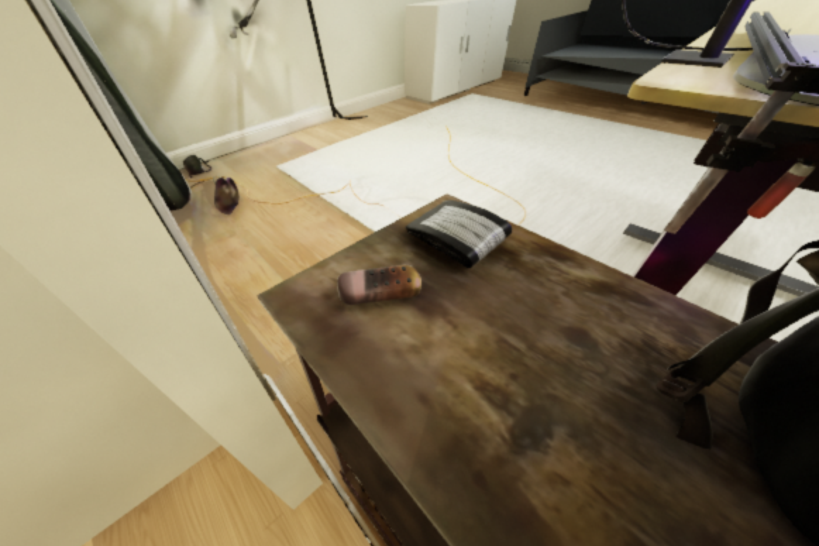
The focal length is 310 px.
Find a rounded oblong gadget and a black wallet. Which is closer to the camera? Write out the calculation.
Rounded oblong gadget: at (406, 285), depth ≈ 35.4 cm
Black wallet: at (453, 222), depth ≈ 42.0 cm
Comparison: 35.4 < 42.0
Answer: rounded oblong gadget
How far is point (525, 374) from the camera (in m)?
0.29
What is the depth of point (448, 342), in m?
0.32
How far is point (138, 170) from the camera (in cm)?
50.2
